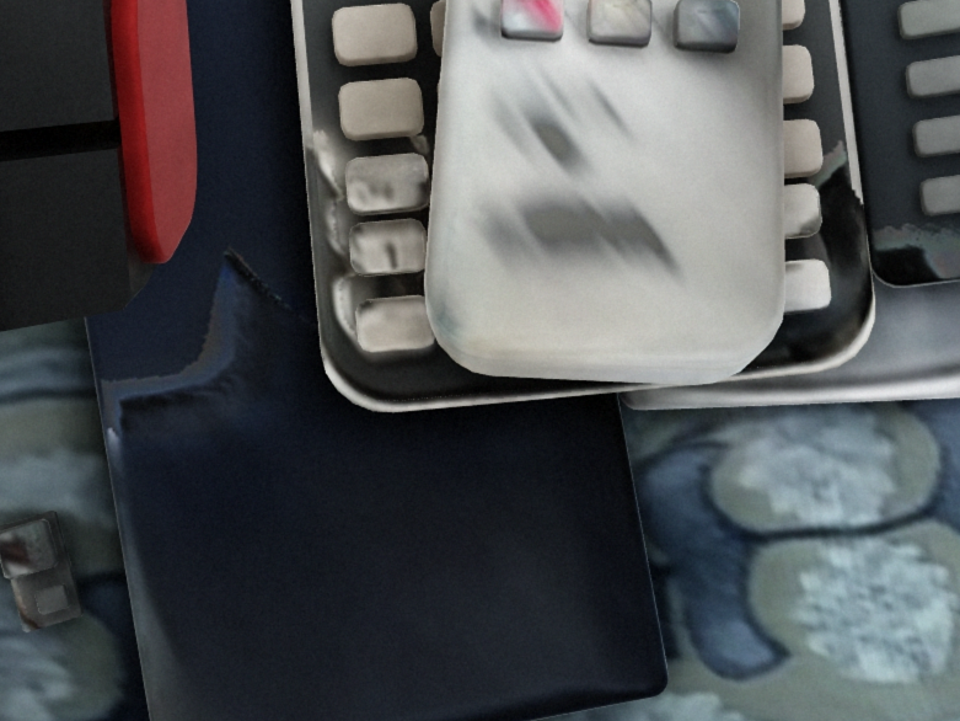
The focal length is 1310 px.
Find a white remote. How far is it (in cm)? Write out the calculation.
Pixel: (676, 36)
Opposite edges: (436, 129), (782, 129)
Apparent span = 782 - 436 = 346 px
Physical span ≈ 4.5 cm
Depth = focal length × physical span / apparent span = 1310 × 4.5 / 346 = 17.0 cm
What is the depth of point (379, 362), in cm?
19.5
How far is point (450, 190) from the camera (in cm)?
16.7
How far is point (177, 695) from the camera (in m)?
0.200
